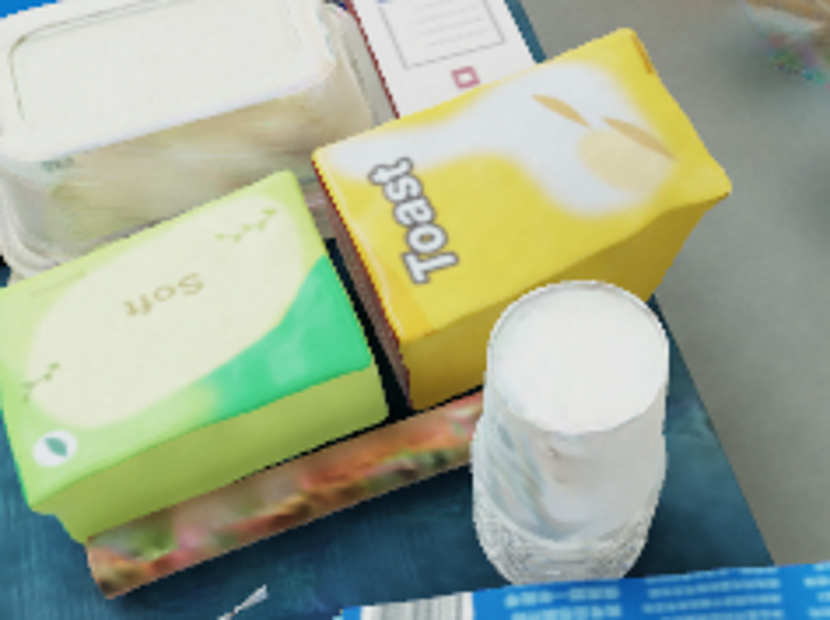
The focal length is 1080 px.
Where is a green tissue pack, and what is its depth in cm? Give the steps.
Pixel: (110, 376)
Opposite edges: (7, 431), (345, 290)
Apparent size = √((345 - 7)² + (431 - 290)²) = 366 px
Physical size ≈ 13.1 cm
Distance from the camera = focal length · physical size / apparent size = 1080 · 13.1 / 366 = 38.7 cm
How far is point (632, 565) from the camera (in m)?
0.436
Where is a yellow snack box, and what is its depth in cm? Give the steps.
Pixel: (439, 222)
Opposite edges: (354, 286), (696, 135)
Apparent size = √((696 - 354)² + (286 - 135)²) = 374 px
Physical size ≈ 15.4 cm
Distance from the camera = focal length · physical size / apparent size = 1080 · 15.4 / 374 = 44.5 cm
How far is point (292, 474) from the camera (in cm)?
43.0
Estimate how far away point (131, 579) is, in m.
0.419
